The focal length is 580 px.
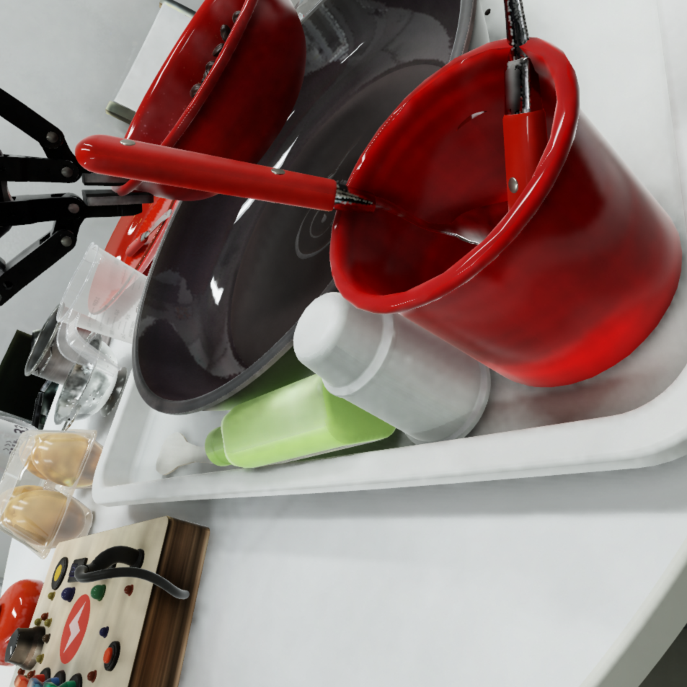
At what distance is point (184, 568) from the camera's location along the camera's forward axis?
1.082 feet

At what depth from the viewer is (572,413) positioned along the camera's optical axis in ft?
0.633

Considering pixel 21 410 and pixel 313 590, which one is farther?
pixel 21 410

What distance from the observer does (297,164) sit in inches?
18.13

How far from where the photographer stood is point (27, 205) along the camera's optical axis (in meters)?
0.305

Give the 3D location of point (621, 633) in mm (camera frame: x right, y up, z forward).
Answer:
(77, -80, 161)

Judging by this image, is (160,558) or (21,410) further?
(21,410)

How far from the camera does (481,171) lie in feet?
0.725

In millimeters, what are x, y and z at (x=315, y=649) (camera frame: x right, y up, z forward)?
(-12, -129, 245)

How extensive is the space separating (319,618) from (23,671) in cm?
28.4

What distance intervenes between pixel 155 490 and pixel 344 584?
0.530 feet

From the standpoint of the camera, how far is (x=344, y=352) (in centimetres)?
19.4

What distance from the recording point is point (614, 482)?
179 mm

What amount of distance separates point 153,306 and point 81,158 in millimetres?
258

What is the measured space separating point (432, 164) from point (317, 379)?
94mm

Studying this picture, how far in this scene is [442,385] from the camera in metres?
0.212

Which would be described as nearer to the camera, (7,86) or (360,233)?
(360,233)
